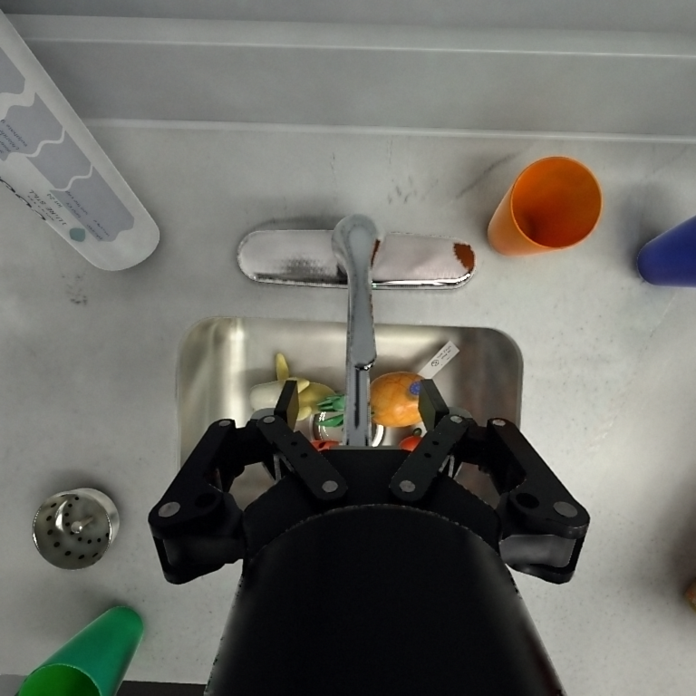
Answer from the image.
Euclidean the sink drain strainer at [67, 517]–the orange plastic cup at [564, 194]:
615 mm.
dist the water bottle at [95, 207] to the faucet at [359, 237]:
225 mm.
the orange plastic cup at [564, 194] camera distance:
309 mm.
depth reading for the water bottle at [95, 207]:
276 mm.
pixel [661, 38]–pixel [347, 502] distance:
409 mm.
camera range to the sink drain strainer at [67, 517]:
366 mm.
